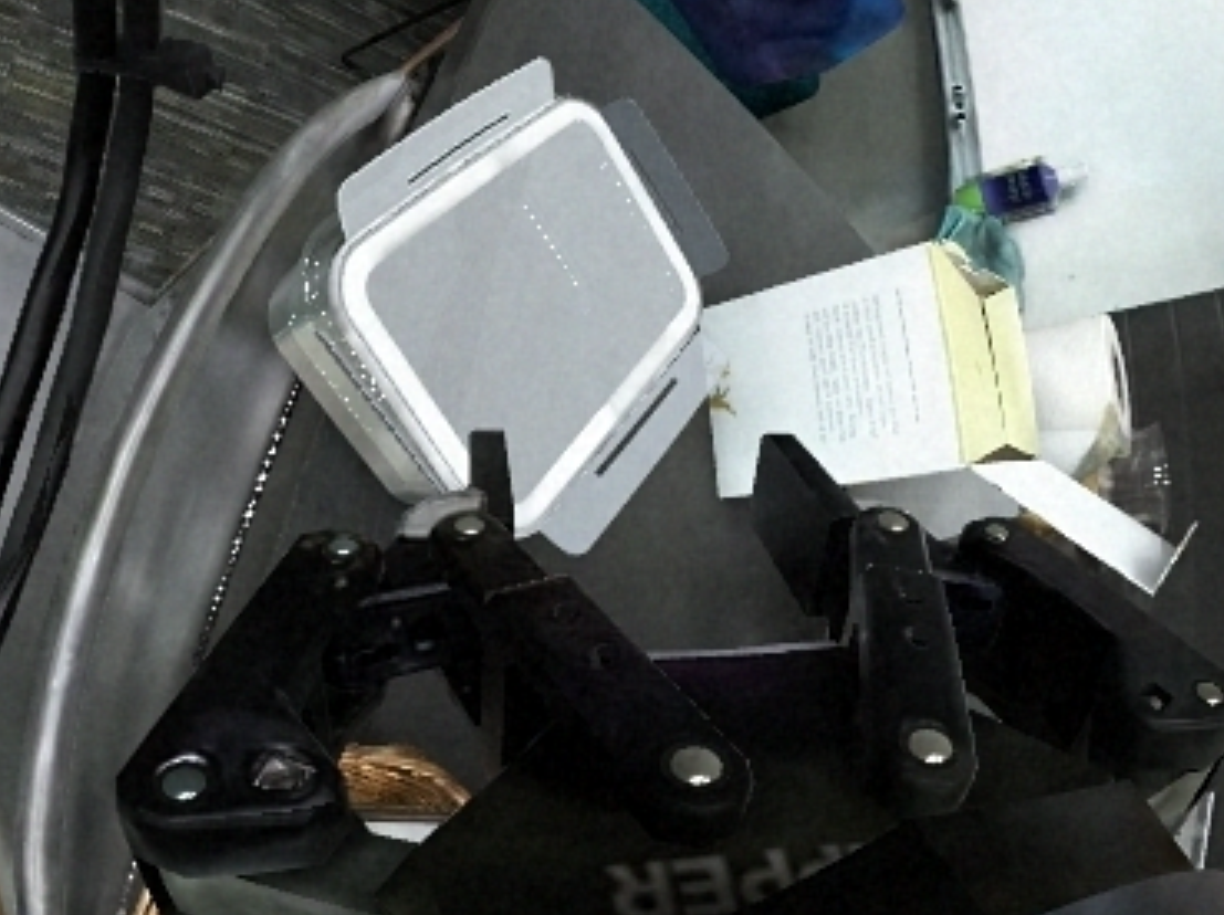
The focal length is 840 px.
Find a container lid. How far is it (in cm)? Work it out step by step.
Pixel: (555, 316)
Endpoints: (411, 133), (656, 460)
Size in pixels = sqrt((656 - 411)^2 + (460 - 133)^2) = 409 px
Physical size ≈ 16.2 cm
Distance from the camera = focal length * physical size / size in pixels = 840 * 16.2 / 409 = 33.3 cm
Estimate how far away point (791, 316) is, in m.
0.44
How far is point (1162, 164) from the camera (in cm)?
77.0
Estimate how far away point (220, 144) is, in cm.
123.8
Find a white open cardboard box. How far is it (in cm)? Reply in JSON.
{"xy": [850, 336], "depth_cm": 41.1}
